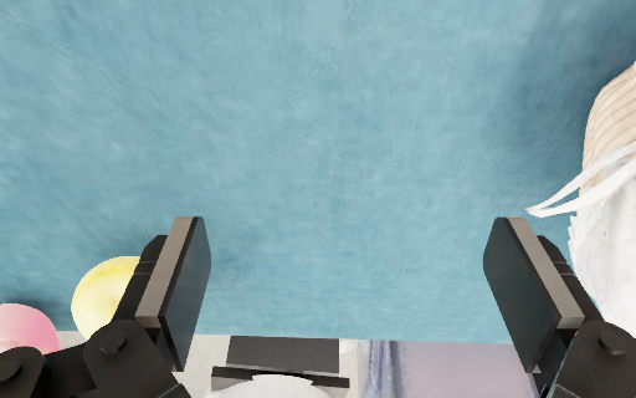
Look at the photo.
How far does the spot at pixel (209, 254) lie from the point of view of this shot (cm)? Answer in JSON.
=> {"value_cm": 13.2}
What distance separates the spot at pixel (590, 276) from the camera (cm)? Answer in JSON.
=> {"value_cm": 22.9}
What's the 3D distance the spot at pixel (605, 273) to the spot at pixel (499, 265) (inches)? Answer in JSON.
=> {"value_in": 4.5}
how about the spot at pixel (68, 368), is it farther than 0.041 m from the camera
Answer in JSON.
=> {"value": true}
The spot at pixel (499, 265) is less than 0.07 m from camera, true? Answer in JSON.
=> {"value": false}
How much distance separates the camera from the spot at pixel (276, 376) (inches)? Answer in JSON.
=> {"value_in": 20.4}
